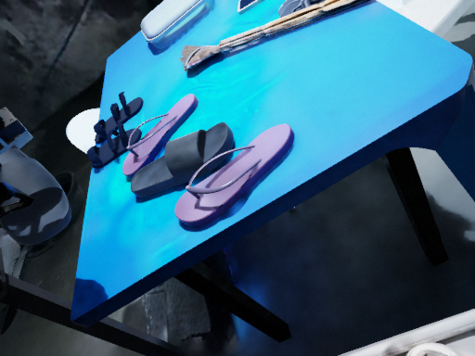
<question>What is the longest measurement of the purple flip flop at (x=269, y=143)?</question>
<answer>around 24.6 cm</answer>
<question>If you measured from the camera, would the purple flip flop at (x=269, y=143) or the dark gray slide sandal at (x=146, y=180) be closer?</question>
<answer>The nearer one is the purple flip flop.</answer>
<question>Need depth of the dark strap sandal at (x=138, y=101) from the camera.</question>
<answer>It's roughly 108.1 cm from the lens.</answer>
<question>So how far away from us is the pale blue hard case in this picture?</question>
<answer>Estimated at 121.0 cm.</answer>
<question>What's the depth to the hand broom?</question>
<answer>It's about 103.5 cm away.</answer>
